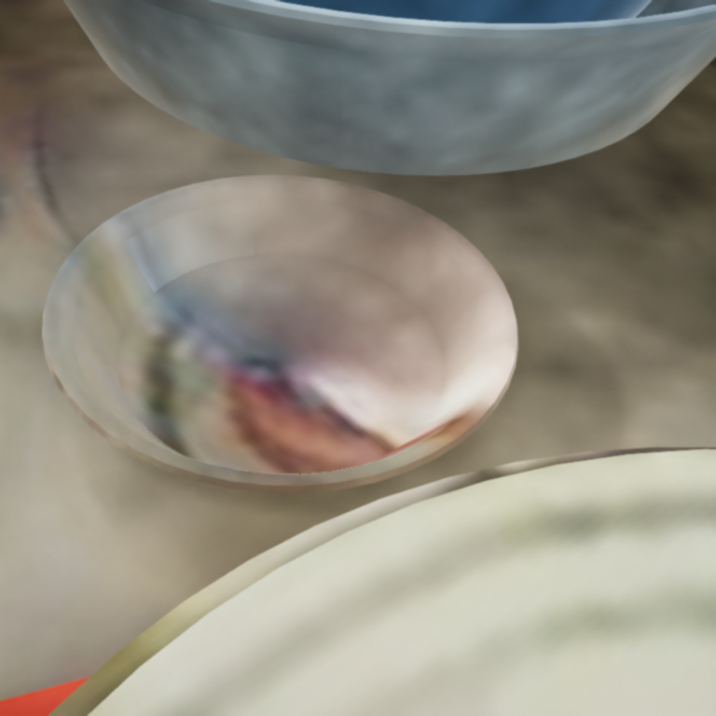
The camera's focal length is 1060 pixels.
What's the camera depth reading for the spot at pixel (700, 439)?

23.2 cm

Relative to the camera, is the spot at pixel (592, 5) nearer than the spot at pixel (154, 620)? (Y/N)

N

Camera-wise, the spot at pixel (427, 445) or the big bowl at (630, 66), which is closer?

The spot at pixel (427, 445)

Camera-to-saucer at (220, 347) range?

23.7 cm

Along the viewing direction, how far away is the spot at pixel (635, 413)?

23.6 cm

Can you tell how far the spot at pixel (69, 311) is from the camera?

22.0 cm

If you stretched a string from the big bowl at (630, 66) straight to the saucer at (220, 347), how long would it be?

11.1 cm

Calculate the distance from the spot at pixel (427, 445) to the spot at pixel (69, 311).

8.1 cm

